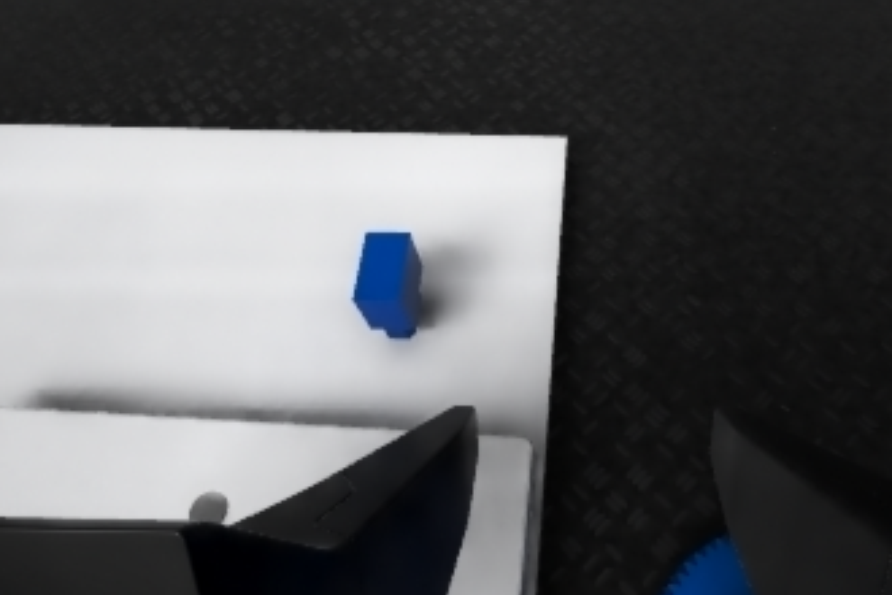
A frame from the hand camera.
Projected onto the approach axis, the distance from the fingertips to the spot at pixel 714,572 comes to 1.5 cm.
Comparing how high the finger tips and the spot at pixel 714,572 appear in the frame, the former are higher.
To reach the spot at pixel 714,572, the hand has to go right.
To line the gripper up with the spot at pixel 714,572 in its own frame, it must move 4.4 cm down.
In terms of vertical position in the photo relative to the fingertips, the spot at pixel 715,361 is further up.
